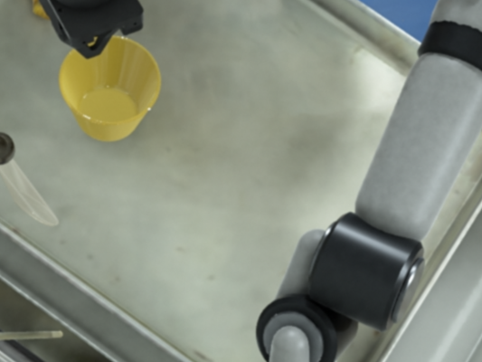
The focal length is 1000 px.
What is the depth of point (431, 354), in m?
0.974
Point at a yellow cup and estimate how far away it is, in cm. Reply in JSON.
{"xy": [132, 78], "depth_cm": 94.4}
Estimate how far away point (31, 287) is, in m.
0.922
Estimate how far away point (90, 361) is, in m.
1.066
